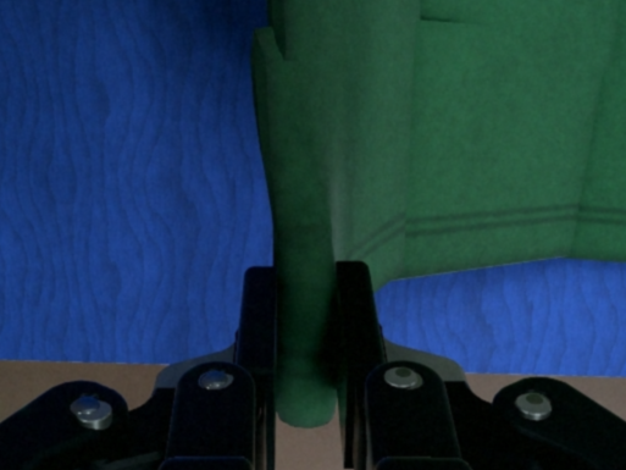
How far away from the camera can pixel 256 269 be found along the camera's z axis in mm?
164

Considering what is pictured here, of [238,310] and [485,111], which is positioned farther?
[238,310]

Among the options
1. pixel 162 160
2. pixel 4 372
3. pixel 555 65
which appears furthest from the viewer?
pixel 4 372

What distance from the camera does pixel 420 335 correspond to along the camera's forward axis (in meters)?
0.313

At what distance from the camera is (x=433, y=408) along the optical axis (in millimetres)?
120

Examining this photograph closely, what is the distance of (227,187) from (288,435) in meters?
0.193

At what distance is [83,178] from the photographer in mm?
293

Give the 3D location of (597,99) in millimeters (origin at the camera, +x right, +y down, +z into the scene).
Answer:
(94, -45, 284)

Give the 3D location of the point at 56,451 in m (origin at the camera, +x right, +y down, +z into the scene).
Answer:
(-0.035, 0.029, 0.115)

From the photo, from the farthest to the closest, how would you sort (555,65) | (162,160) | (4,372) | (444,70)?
(4,372) > (162,160) > (555,65) > (444,70)

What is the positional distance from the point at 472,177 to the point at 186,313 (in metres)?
0.115

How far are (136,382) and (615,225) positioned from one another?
0.251m

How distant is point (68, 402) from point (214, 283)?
182 millimetres

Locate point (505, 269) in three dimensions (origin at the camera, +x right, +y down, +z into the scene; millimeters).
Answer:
(69, 12, 306)

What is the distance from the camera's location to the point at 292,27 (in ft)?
0.571

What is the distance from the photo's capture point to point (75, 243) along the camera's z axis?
11.80 inches

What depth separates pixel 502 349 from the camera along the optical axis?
0.315 meters

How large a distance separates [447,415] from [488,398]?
13.19 inches

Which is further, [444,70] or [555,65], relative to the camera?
[555,65]

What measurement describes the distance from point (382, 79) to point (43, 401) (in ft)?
0.419

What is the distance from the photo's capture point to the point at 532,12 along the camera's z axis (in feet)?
0.846

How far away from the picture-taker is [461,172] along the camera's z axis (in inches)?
10.15

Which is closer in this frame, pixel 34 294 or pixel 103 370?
pixel 34 294
